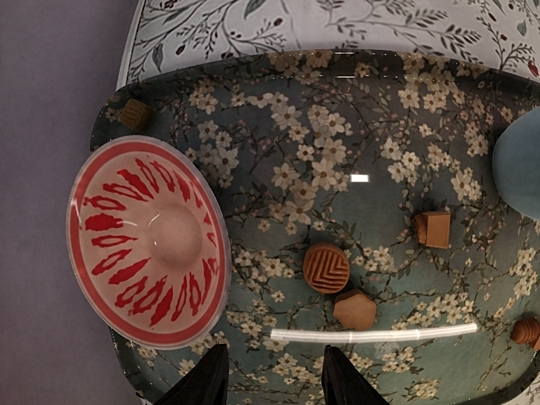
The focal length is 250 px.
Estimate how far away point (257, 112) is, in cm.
16.1
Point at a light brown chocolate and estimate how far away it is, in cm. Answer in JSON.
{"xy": [359, 315], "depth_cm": 14.1}
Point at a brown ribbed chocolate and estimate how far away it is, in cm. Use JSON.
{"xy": [521, 329], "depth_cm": 11.7}
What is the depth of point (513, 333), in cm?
12.4
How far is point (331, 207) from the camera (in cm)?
15.4
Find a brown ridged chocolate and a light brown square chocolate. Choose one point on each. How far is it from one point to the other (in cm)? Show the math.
Brown ridged chocolate: pixel (332, 273), depth ≈ 14.0 cm
Light brown square chocolate: pixel (426, 223), depth ≈ 12.9 cm
Difference in the image plane ≈ 6.3 cm
Depth difference = 14.0 - 12.9 = 1.1 cm
Distance = √(difference in the image plane² + depth difference²) = √(6.3² + 1.1²) = 6.4 cm
